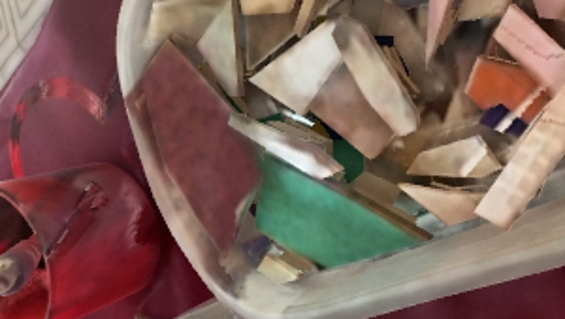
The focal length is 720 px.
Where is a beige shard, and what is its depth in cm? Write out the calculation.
Position in the image: (368, 70)
Endpoints: (339, 18), (409, 133)
Apparent span = √((409 − 339)² + (133 − 18)²) = 135 px
Actual span ≈ 5.9 cm
Distance from the camera = focal length × actual span ÷ apparent span = 720 × 5.9 ÷ 135 = 31.5 cm
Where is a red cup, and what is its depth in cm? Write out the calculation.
Position in the image: (83, 270)
Endpoints: (20, 177), (86, 314)
Apparent span = √((86 − 20)² + (314 − 177)²) = 152 px
Actual span ≈ 8.8 cm
Distance from the camera = focal length × actual span ÷ apparent span = 720 × 8.8 ÷ 152 = 41.7 cm
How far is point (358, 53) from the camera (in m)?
0.313
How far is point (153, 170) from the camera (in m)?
0.373
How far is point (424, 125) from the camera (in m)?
0.328
